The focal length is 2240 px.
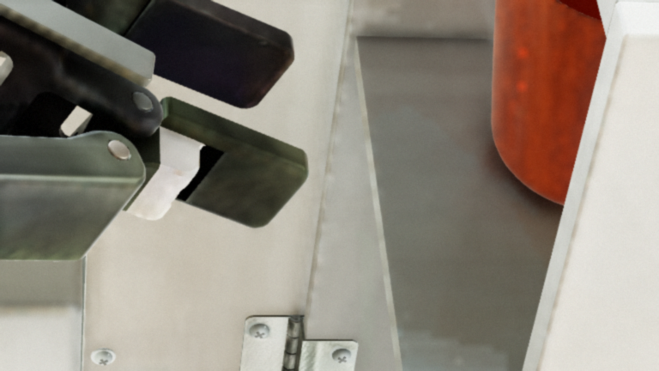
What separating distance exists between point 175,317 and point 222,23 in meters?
0.32

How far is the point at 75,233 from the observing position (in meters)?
0.45

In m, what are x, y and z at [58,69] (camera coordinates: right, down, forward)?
(-0.055, -0.024, 0.454)

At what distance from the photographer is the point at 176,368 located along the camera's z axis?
83.3 centimetres

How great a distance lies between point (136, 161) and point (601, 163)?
0.331 ft

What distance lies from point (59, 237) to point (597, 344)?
10.9 centimetres

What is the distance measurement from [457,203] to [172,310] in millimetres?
183

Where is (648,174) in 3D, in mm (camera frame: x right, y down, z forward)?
(57, -2, 402)

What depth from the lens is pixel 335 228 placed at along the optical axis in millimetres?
768

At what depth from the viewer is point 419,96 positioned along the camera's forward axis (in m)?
0.69

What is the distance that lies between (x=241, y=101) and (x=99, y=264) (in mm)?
276

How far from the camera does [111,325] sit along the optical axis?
2.663 feet

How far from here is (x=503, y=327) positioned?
62.4 cm

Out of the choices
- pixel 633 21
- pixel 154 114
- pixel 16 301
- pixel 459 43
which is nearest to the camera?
pixel 633 21

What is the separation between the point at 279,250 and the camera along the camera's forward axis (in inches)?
31.13

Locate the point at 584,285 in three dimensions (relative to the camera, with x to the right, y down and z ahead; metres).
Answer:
(0.048, 0.019, 0.422)

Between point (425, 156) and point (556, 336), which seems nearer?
point (556, 336)

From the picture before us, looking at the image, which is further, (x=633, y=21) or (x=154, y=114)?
(x=154, y=114)

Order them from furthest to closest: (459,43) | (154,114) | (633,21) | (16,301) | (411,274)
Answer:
1. (16,301)
2. (459,43)
3. (411,274)
4. (154,114)
5. (633,21)

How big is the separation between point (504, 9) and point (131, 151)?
7.75 inches

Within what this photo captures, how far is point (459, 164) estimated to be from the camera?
668 millimetres

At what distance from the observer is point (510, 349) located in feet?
2.03

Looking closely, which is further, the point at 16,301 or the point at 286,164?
the point at 16,301
